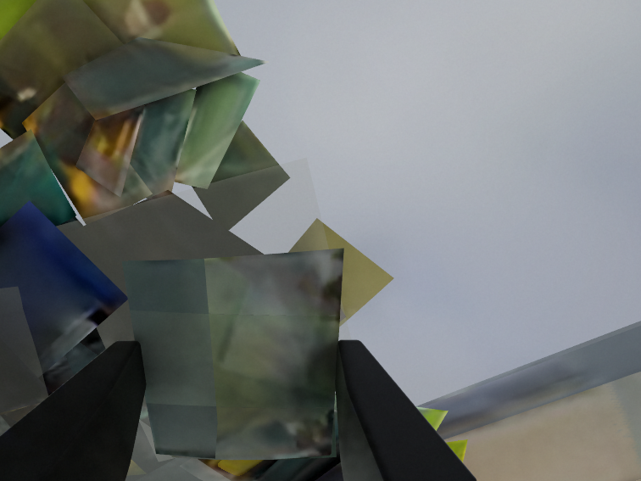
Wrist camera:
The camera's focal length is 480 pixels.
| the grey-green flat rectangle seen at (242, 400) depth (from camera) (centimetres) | 9.1 |
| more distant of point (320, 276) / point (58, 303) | point (58, 303) |
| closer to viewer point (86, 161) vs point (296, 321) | point (296, 321) |
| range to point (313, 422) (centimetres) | 9.5 |
